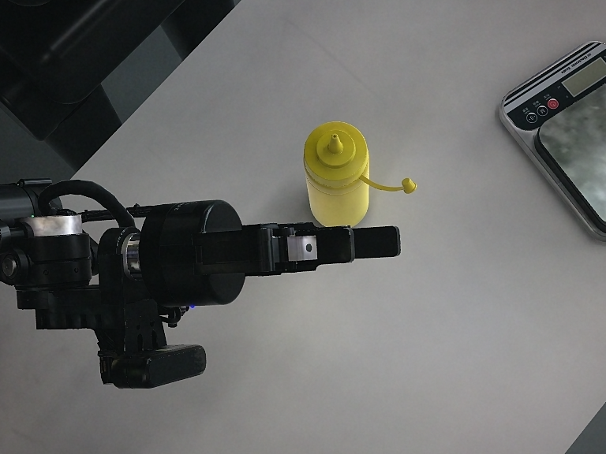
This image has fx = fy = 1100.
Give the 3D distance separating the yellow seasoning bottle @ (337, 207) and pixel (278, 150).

roughly 0.5 feet

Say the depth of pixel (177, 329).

roughly 3.9 feet

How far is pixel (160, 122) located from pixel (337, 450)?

roughly 1.4 feet

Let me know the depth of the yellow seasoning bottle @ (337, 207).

roughly 3.7 feet

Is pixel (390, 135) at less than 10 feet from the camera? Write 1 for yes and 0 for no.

1

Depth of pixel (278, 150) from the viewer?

roughly 4.0 feet

